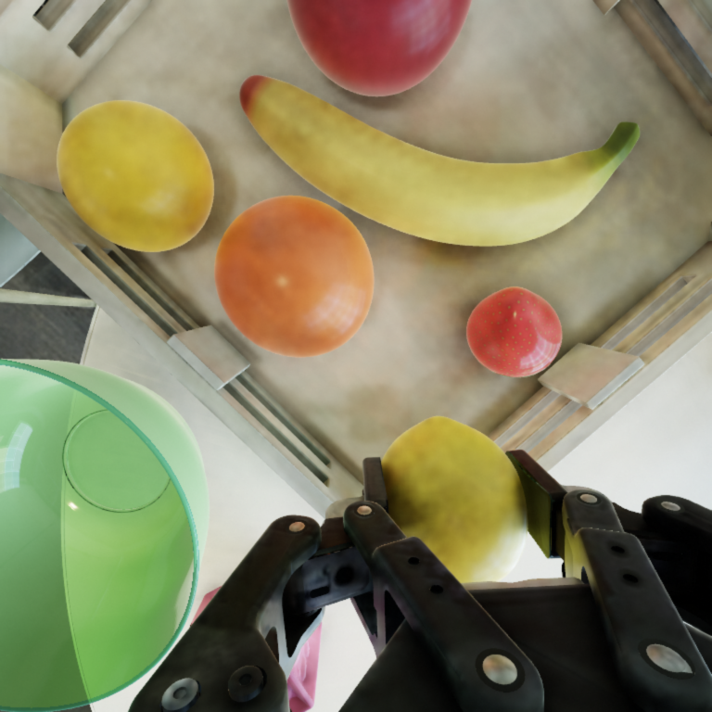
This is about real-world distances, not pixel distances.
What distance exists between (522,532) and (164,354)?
0.515ft

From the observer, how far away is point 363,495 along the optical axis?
136 mm

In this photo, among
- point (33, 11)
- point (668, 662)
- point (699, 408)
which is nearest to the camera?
point (668, 662)

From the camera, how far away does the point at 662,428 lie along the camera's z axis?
0.247 meters

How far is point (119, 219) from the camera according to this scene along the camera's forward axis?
172 millimetres

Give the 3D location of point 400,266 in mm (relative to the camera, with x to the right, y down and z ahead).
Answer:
(24, -48, 225)

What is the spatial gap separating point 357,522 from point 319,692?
9.49 inches

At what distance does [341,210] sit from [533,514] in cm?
16.7

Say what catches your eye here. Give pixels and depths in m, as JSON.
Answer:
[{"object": "red strawberry", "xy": [521, 339], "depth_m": 0.189}, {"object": "yellow fruit", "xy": [128, 150], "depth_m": 0.161}, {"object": "orange fruit", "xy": [297, 260], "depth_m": 0.155}, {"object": "yellow banana", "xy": [395, 184], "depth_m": 0.182}]

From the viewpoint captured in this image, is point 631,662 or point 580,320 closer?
point 631,662

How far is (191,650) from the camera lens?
0.073m

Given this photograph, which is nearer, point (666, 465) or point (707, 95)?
point (707, 95)

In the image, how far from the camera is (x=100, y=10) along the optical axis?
196mm

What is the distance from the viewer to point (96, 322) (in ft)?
0.765

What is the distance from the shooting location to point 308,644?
240 millimetres

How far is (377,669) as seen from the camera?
0.071 meters

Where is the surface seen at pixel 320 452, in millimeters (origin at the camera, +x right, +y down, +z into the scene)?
(-20, 54, 232)

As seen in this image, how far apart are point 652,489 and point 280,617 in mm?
256
